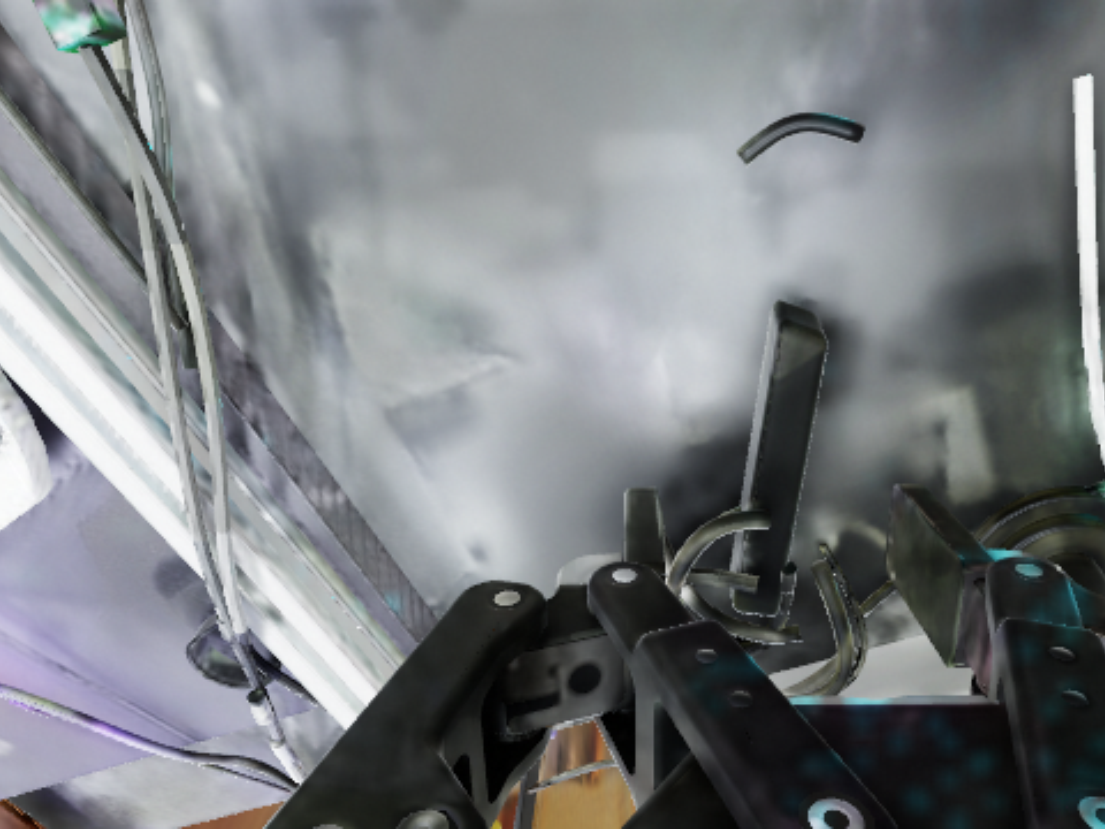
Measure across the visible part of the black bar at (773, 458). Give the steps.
Real size ≈ 2.1 cm
Edges: (748, 454), (805, 463)
Size in the image = √((805 - 748)² + (463 - 454)²) = 58 px
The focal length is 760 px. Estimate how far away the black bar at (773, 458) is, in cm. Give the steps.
Distance from the camera = focal length · real size / size in the image = 760 · 2.1 / 58 = 27.5 cm
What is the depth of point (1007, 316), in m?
0.263
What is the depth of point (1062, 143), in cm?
23.3
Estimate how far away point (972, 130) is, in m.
0.232
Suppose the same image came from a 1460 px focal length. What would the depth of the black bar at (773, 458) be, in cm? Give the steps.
Distance from the camera = focal length · real size / size in the image = 1460 · 2.1 / 58 = 52.9 cm
